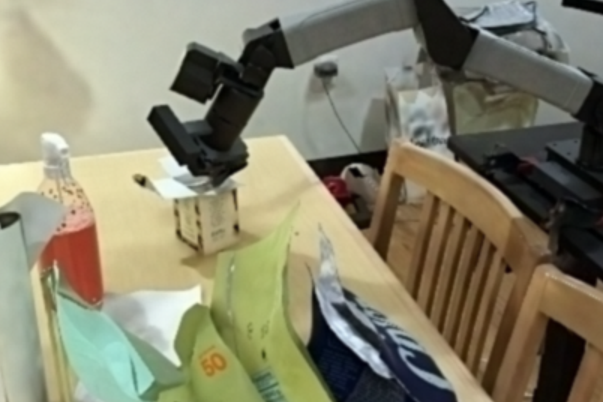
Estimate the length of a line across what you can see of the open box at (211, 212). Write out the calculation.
True size ≈ 17.8 cm
Endpoints: (167, 156), (236, 244)
Apparent size = sqrt((236 - 167)^2 + (244 - 156)^2) = 112 px
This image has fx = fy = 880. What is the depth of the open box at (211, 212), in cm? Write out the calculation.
Distance = focal length * true size / apparent size = 880 * 17.8 / 112 = 139.9 cm
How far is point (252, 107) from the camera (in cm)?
121.7
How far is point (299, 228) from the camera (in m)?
1.469
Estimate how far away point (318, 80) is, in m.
3.301
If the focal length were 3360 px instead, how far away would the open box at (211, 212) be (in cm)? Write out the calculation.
Distance = focal length * true size / apparent size = 3360 * 17.8 / 112 = 534.0 cm
